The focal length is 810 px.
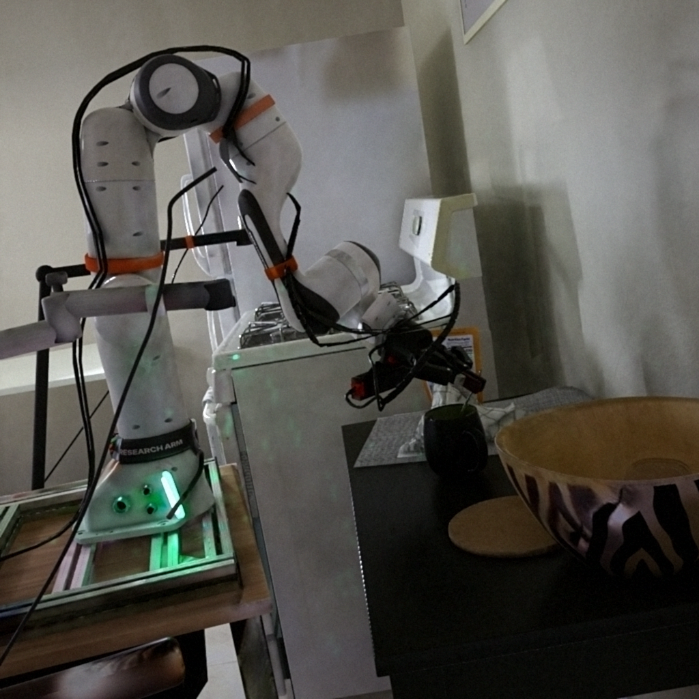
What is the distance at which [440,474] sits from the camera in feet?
4.312

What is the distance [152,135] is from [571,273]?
34.37 inches

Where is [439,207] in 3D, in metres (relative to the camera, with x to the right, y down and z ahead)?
(0.199, -0.316, 1.788)

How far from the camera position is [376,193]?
2553 mm

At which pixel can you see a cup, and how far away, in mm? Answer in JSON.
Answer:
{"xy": [454, 449], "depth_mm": 1282}

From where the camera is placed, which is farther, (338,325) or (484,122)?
(484,122)

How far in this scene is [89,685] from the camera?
92.9 centimetres

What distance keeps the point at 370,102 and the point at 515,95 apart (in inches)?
29.48

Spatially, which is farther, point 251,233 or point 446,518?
point 251,233

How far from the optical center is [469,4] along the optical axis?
213.0 centimetres

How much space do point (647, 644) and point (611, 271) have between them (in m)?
0.687

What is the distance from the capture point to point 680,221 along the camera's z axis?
1084 mm

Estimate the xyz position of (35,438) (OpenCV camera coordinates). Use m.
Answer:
(-0.644, 0.183, 1.655)

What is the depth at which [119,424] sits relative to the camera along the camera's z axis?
4.100 feet

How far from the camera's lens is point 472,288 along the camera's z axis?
5.980 feet

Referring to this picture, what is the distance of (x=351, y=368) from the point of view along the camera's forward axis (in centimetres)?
184.9

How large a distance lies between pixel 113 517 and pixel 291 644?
2.924 feet

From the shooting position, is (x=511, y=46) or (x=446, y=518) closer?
(x=446, y=518)
